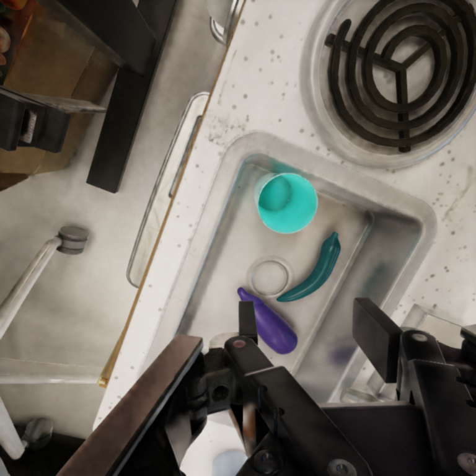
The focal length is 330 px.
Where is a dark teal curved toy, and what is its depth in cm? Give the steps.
Position in the image: (320, 271)
Edges: (292, 301), (339, 243)
Apparent span = √((339 − 292)² + (301 − 243)²) = 75 px
True span ≈ 7.7 cm
Depth = focal length × true span / apparent span = 330 × 7.7 / 75 = 33.9 cm
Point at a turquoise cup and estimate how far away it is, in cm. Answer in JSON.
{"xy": [294, 199], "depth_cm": 30.9}
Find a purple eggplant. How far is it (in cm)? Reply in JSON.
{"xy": [274, 339], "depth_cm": 33.1}
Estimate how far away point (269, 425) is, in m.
0.082
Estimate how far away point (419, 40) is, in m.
0.223
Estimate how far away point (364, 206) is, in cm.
31.1
